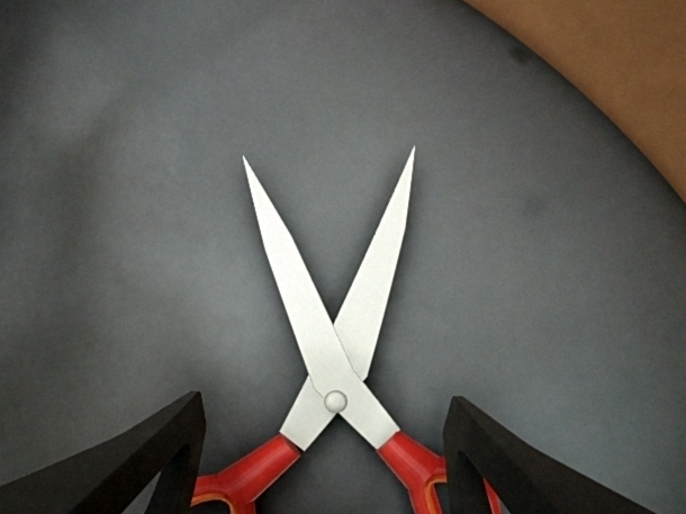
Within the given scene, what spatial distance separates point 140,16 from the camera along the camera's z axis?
0.536 feet

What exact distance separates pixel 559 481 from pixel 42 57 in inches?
9.79

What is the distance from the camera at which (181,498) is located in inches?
3.48

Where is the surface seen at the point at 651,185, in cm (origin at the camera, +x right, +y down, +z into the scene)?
(13.4, -3.3, 15.2)

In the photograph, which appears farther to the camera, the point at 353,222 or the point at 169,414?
the point at 353,222

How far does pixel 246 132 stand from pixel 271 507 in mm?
131

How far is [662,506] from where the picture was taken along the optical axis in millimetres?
122

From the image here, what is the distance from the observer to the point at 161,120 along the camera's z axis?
0.493 feet

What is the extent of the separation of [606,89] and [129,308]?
0.203 m

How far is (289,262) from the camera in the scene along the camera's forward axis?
5.15 inches

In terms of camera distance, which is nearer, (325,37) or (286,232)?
(286,232)

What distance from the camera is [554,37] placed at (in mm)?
148

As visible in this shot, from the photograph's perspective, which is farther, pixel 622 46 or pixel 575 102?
pixel 575 102

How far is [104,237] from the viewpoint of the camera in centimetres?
14.0

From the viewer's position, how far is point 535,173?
150 mm

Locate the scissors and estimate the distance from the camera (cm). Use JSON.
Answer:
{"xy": [348, 358], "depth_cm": 12.5}

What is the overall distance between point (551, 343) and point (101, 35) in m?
0.229

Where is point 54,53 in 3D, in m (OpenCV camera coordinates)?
(-0.136, -0.102, 0.159)
